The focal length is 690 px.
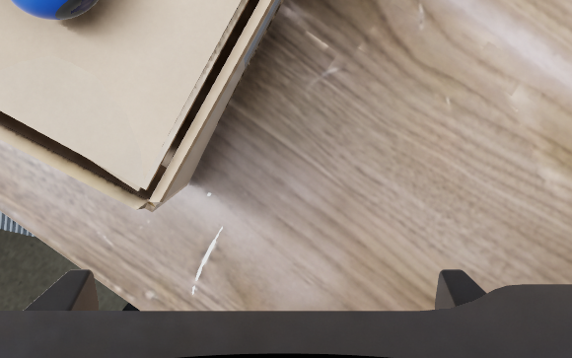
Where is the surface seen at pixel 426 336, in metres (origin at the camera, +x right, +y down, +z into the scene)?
(0.004, 0.004, 0.018)

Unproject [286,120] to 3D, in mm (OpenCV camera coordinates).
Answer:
(0, -29, 342)

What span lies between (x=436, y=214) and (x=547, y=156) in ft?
0.206

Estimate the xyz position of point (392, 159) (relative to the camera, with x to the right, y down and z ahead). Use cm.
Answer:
(5.3, -1.0, 34.5)

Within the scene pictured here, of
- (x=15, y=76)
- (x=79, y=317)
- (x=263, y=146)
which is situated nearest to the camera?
(x=79, y=317)

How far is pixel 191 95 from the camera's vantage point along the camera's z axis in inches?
9.19

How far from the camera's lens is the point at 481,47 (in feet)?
1.120

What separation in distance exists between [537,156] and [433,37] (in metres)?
0.079

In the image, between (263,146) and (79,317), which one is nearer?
(79,317)

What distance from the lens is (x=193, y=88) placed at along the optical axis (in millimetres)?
233

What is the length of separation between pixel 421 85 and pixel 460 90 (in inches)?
0.76

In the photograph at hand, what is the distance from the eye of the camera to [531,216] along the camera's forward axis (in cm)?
34.8

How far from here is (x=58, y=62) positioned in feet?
0.758

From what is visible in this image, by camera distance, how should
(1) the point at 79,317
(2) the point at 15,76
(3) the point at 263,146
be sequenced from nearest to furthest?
(1) the point at 79,317 → (2) the point at 15,76 → (3) the point at 263,146

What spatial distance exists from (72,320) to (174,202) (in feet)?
1.078

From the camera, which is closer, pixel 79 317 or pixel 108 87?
pixel 79 317

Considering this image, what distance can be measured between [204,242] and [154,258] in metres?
0.026

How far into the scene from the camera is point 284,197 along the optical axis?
345mm

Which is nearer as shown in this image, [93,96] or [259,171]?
[93,96]

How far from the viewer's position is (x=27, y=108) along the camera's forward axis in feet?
0.759

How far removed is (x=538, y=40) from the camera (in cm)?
34.2

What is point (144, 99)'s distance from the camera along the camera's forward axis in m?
0.232

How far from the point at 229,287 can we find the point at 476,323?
33.4 cm
